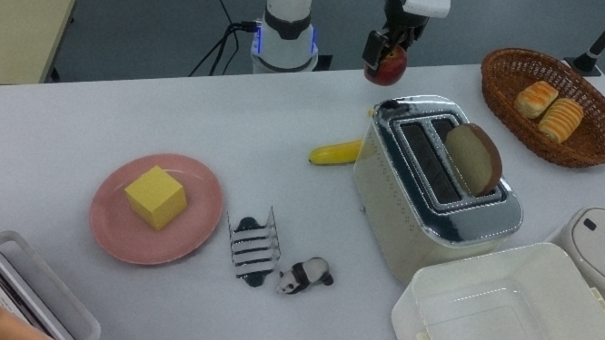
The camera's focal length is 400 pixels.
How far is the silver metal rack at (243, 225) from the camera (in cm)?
64.8
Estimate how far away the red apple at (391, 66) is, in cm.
73.8
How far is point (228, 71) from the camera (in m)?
1.97
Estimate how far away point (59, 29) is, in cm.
99.4
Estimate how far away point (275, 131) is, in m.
0.80
